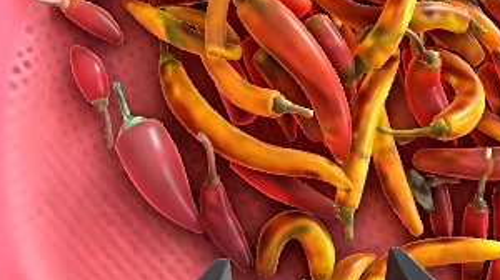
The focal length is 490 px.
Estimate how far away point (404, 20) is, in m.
0.202
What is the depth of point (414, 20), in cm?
21.4
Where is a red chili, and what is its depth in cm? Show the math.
Pixel: (155, 180)
Opposite edges: (113, 83), (185, 228)
Apparent size = √((185 - 113)² + (228 - 83)²) = 162 px
Physical size ≈ 7.1 cm
Distance = focal length · physical size / apparent size = 490 · 7.1 / 162 = 21.5 cm
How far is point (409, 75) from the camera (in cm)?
22.3
